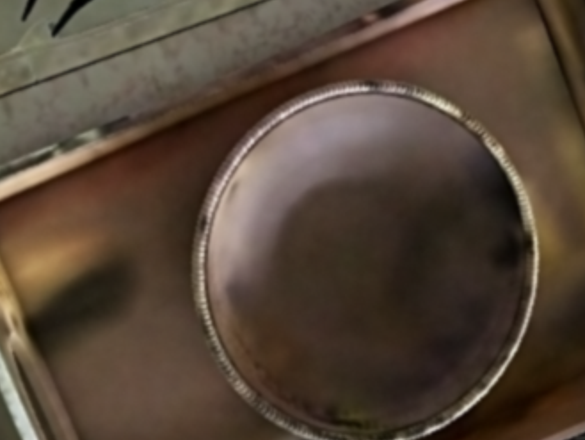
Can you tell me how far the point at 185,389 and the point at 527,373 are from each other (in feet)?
0.876

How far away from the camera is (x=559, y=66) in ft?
2.738

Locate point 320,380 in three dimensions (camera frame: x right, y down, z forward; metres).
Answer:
(0.019, 0.113, 0.774)

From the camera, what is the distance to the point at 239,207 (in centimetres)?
73.9

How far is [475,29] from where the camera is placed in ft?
2.663

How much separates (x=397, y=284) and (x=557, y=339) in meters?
0.144

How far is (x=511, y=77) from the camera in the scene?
82.4 centimetres

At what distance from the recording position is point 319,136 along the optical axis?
0.754m

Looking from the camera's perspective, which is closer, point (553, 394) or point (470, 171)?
point (470, 171)

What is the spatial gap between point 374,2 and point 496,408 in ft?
1.059

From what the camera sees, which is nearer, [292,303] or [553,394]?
[292,303]

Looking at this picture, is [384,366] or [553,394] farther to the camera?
[553,394]

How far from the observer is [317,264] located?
784 millimetres

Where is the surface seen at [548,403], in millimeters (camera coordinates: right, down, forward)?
(193, 138, 846)

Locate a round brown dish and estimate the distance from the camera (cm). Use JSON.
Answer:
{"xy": [328, 325], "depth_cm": 79.0}

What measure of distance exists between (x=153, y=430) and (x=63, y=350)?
3.48 inches

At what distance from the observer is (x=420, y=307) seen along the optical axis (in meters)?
0.803

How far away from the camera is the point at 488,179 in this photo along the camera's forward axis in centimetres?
77.7
